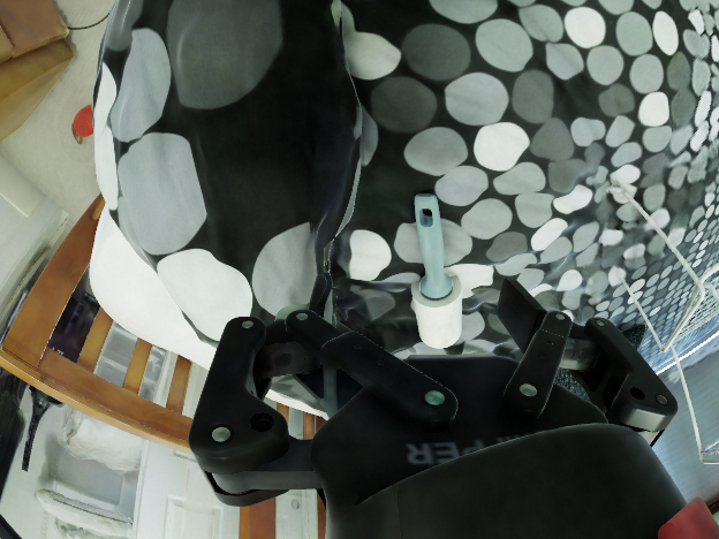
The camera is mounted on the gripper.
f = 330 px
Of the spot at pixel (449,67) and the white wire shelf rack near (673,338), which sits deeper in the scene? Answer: the white wire shelf rack near (673,338)
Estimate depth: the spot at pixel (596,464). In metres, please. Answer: 0.032 metres
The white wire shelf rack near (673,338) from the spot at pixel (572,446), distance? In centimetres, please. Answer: 48.1 centimetres
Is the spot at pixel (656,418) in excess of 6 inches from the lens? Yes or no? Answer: no
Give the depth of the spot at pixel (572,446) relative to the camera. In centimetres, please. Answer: 3.5 centimetres
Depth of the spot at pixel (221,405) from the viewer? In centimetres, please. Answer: 7.2 centimetres
